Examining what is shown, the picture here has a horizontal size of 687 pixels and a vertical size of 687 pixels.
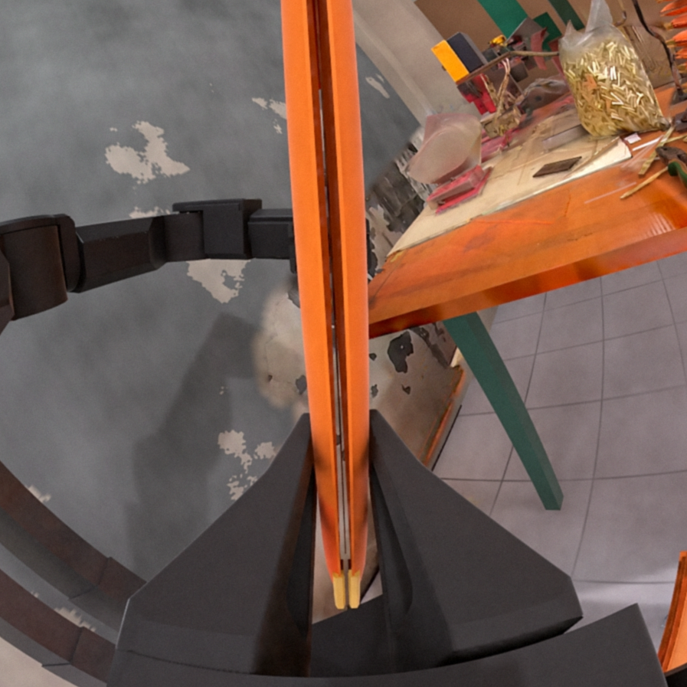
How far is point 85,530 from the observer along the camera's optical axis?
23.44 inches

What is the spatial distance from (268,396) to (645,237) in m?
0.869

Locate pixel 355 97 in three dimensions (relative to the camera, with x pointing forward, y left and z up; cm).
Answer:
(5.9, -0.3, 4.5)

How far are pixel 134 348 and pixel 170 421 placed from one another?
184 mm

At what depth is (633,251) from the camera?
0.248 meters

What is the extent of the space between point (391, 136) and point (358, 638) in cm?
189.7

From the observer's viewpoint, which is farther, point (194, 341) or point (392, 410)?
point (392, 410)

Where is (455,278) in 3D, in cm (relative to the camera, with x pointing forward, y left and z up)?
(42.2, -13.1, 7.5)

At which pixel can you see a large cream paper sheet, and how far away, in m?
[507,180], 0.589 m

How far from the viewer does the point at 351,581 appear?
10.1cm

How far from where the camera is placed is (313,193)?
61 millimetres

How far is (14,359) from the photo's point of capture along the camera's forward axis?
0.565 metres

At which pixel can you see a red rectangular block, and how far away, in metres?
(438, 197), 0.689 metres

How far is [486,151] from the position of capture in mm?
860

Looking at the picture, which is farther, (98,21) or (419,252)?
(98,21)

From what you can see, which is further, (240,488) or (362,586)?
(362,586)

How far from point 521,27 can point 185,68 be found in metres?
1.006

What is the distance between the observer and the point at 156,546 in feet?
2.257

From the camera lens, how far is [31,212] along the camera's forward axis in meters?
0.608
